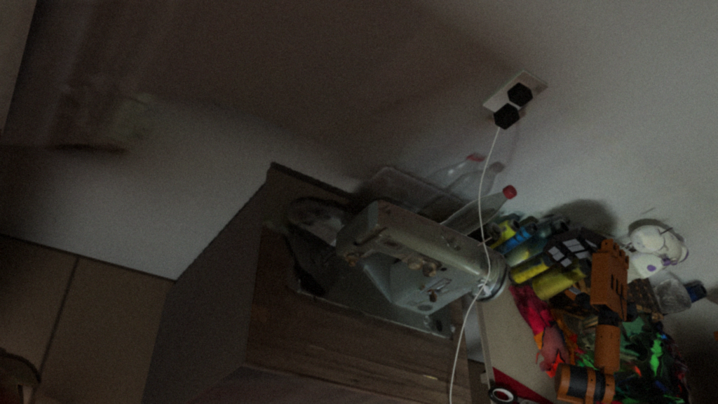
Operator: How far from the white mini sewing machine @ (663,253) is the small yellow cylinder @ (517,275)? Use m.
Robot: 0.40
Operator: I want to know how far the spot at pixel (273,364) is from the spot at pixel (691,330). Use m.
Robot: 1.96
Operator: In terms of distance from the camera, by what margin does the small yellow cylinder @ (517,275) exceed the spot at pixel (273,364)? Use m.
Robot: 0.48
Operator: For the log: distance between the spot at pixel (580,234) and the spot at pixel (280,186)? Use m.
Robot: 0.72
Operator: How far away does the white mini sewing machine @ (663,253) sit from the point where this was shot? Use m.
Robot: 1.53
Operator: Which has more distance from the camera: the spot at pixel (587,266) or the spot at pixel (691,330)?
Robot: spot at pixel (691,330)
